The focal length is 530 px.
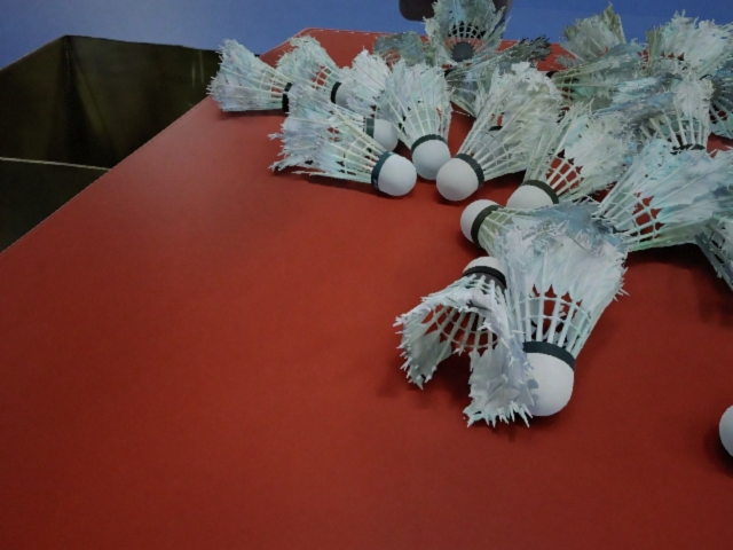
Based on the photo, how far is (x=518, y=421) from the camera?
221 millimetres

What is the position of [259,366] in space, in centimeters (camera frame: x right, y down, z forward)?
(-5.0, 4.3, 24.9)

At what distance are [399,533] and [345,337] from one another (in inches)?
3.82

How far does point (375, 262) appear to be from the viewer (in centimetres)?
30.2

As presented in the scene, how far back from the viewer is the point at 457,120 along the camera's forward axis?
1.425ft

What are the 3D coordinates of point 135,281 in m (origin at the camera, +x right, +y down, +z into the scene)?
(-0.131, 0.004, 0.299)

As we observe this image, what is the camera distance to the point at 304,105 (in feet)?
1.20

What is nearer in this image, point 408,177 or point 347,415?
point 347,415

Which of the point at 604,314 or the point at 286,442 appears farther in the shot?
the point at 604,314

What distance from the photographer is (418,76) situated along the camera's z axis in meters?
0.38

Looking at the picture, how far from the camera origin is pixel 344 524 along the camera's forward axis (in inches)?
7.56

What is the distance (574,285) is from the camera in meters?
0.23

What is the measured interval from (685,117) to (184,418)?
393mm

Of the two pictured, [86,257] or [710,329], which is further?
[86,257]

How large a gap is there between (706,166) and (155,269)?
30.3cm

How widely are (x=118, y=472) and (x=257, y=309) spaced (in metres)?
0.10

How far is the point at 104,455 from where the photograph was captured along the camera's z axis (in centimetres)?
21.7
